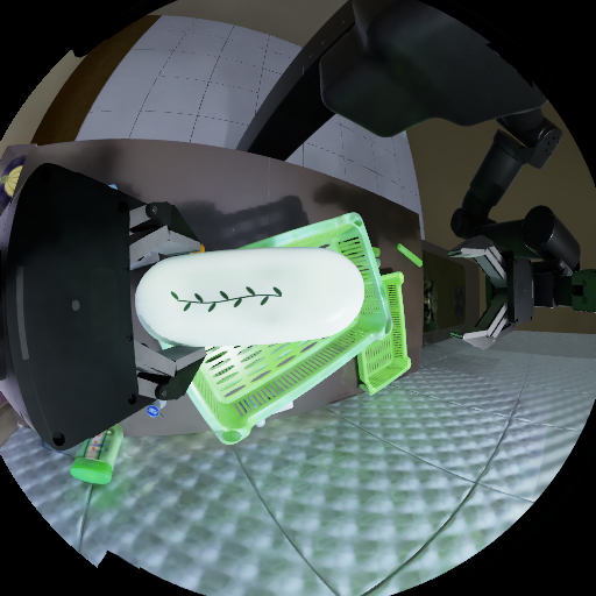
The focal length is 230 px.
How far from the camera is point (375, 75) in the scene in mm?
201

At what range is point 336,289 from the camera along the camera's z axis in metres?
0.15

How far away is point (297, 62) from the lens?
0.38 meters

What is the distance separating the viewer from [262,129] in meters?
0.56

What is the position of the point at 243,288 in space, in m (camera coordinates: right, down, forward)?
(-0.033, -0.006, 0.137)

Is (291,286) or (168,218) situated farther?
(291,286)

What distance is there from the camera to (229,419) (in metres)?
0.24

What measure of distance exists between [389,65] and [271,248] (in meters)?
0.30

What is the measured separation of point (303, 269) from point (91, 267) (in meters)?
0.11

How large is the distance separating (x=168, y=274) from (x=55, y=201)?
0.10 metres

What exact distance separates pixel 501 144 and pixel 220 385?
65.3 centimetres

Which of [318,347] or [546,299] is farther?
[318,347]

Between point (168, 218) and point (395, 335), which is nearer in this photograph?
point (168, 218)

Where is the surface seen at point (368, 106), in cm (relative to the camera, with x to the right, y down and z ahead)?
(11.3, -30.6, 27.0)

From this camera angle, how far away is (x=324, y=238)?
348 millimetres

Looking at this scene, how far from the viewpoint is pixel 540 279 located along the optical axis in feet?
0.58

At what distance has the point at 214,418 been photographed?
0.699 ft
